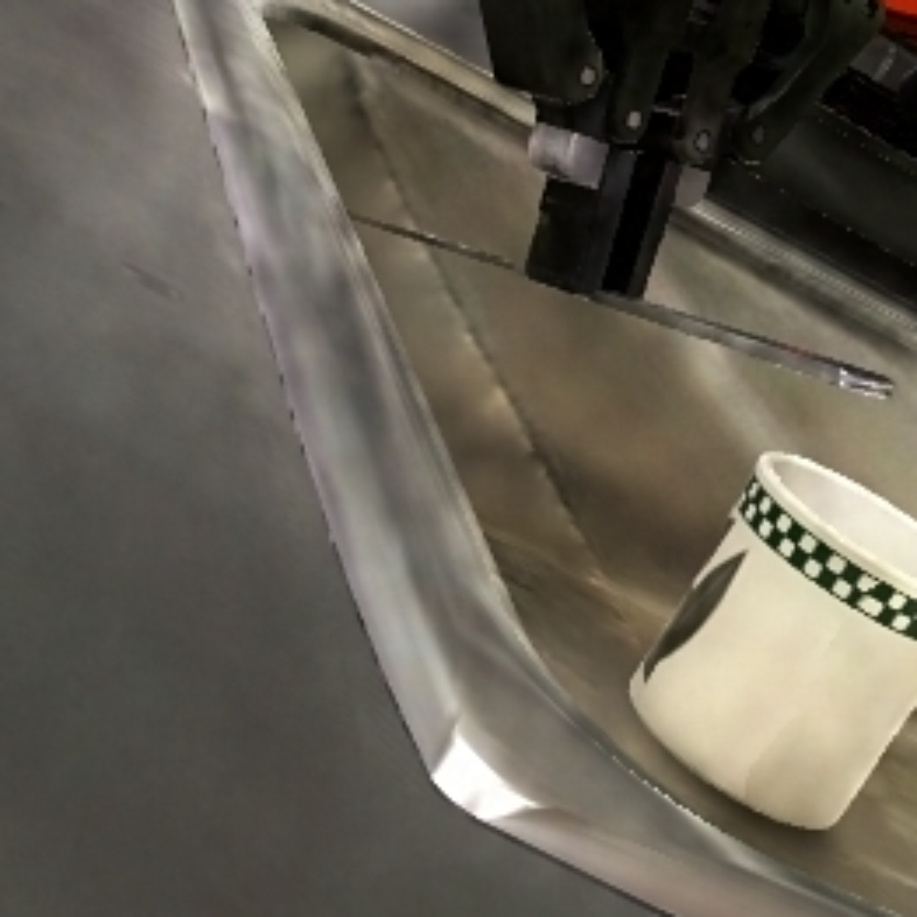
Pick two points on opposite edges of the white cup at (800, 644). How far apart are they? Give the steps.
Physical span ≈ 7.4 cm
Endpoints: (697, 575), (909, 716)
Apparent span = √((909 − 697)² + (716 − 575)²) = 255 px
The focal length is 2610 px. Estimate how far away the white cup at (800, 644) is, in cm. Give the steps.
Distance from the camera = focal length × physical span ÷ apparent span = 2610 × 7.4 ÷ 255 = 75.7 cm
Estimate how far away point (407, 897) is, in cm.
28.2
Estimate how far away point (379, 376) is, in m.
0.443
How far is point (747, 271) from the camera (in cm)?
85.1
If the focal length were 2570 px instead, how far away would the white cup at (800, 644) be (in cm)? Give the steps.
Distance from the camera = focal length × physical span ÷ apparent span = 2570 × 7.4 ÷ 255 = 74.6 cm
